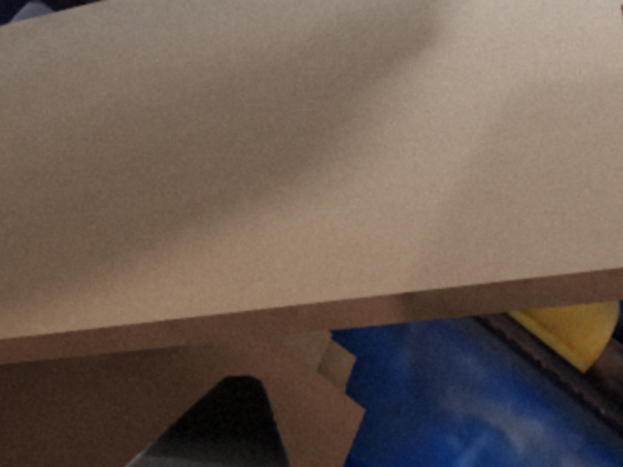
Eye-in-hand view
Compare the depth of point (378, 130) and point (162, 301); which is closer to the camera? point (162, 301)
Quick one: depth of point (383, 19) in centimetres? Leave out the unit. 16.6
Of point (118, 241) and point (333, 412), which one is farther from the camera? point (333, 412)
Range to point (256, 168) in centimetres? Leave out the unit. 10.6
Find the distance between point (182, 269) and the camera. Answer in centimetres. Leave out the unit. 8.4
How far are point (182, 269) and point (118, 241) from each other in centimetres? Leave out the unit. 1.5
